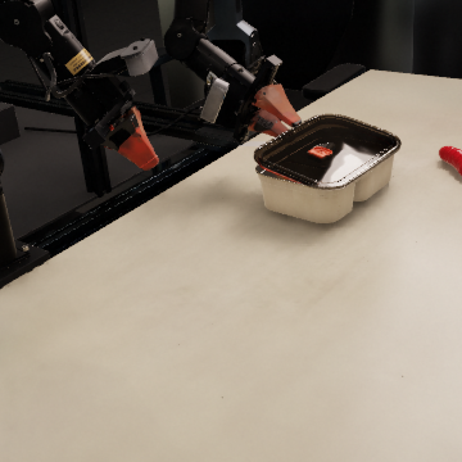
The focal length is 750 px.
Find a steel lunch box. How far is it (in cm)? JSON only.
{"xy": [285, 199], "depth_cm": 108.9}
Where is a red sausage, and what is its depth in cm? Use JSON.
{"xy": [461, 158], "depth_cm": 117.3}
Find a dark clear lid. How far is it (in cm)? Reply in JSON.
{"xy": [286, 155], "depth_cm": 109.7}
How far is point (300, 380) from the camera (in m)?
0.777
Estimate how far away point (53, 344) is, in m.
0.873
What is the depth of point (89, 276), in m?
1.004
